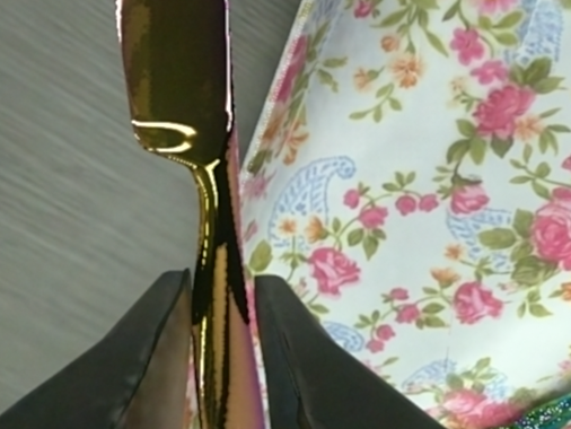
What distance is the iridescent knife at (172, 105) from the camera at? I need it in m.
0.096 m
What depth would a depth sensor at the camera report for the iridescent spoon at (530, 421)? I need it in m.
0.236 m
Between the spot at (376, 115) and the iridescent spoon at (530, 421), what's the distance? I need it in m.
0.143 m
